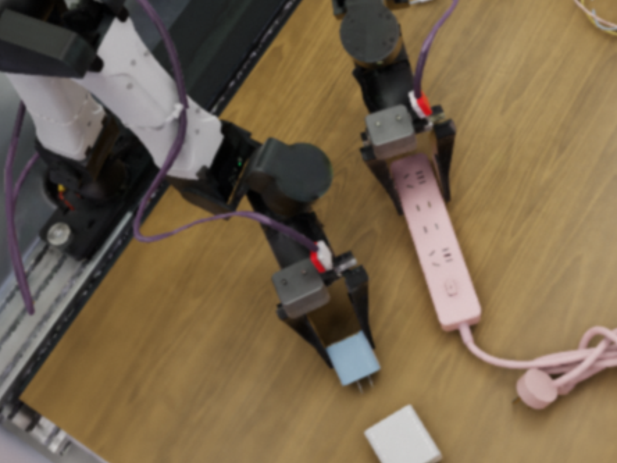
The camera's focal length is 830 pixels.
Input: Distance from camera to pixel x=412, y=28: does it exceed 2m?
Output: no
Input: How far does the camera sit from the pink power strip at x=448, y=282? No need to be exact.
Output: 0.87m
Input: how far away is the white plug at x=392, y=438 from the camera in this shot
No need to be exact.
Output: 0.81m
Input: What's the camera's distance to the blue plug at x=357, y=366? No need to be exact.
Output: 0.85m
